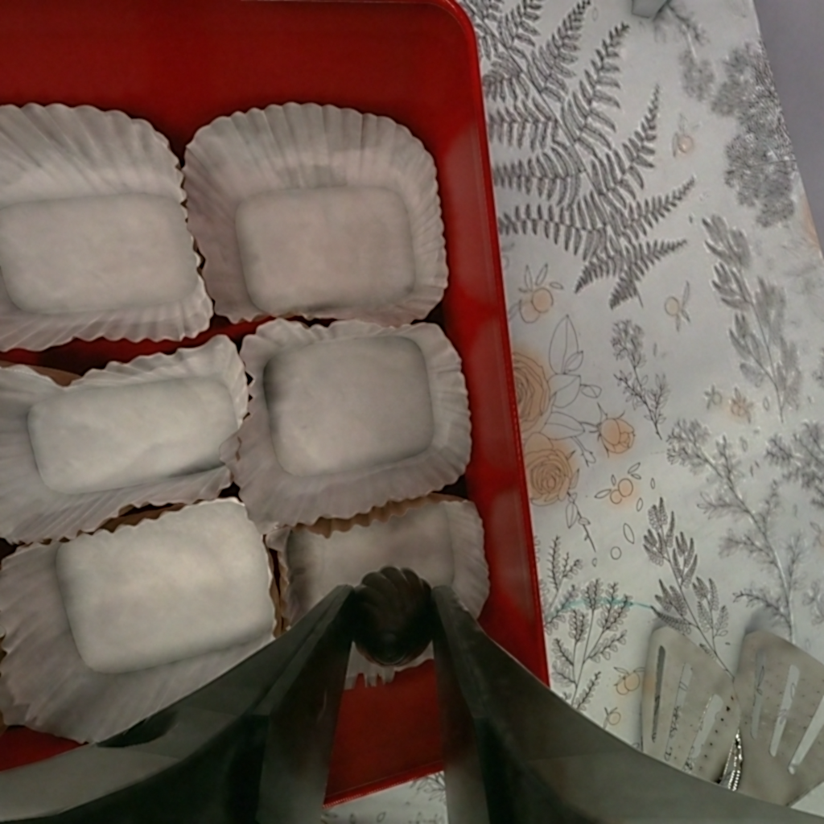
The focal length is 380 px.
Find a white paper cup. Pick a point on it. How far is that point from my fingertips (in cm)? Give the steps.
Where the fingertips would meet: at (390, 578), depth ≈ 11.8 cm
White paper cup: at (304, 187), depth ≈ 14.4 cm
Forward = object depth − fingertip depth = 14.4 − 11.8 = 2.6 cm
Right of the fingertips ≈ -3.4 cm
Down from the fingertips ≈ -13.7 cm
Total distance = √(forward² + right² + down²) = √(2.6² + (-3.4)² + (-13.7)²) = 14.4 cm
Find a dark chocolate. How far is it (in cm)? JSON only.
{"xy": [391, 624], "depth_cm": 10.6}
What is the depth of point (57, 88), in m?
0.100
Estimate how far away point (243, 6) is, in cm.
8.5
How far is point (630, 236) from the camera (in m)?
0.172
